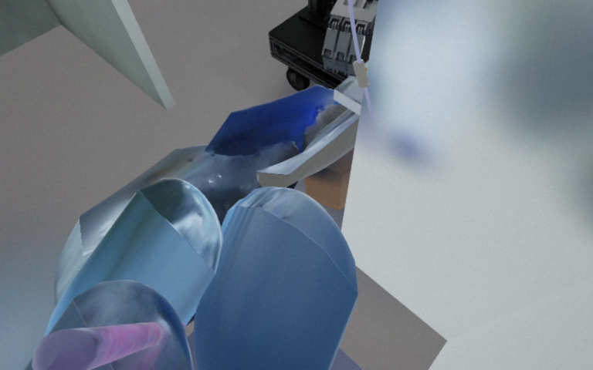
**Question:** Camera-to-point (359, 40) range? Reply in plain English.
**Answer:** About 0.81 meters from the camera.

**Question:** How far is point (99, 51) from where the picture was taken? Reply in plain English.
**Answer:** Estimated at 2.13 meters.

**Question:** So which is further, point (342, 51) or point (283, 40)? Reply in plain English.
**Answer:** Looks like point (283, 40).

